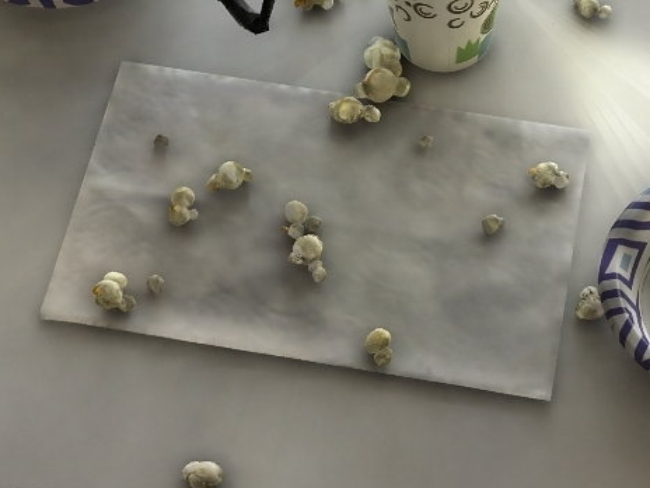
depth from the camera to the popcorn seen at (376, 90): Approximately 4.1 feet.
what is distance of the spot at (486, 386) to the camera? Approximately 3.8 feet.
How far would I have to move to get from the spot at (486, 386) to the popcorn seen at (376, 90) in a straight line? Approximately 0.6 feet.
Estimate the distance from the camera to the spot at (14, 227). Approximately 4.0 feet.
